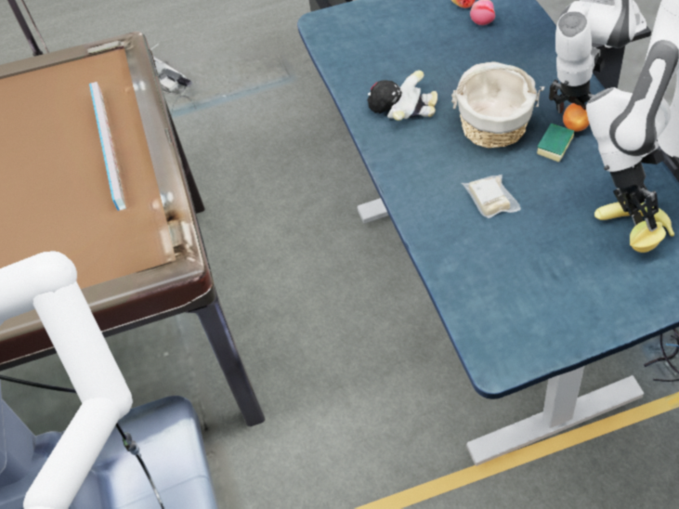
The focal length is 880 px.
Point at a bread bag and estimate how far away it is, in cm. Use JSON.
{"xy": [491, 196], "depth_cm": 219.3}
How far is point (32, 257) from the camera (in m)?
1.538
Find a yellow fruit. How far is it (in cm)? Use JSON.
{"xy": [642, 234], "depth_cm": 206.9}
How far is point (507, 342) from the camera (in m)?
1.984
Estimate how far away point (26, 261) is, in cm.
153.7
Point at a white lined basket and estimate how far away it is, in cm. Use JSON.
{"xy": [498, 106], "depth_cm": 241.7}
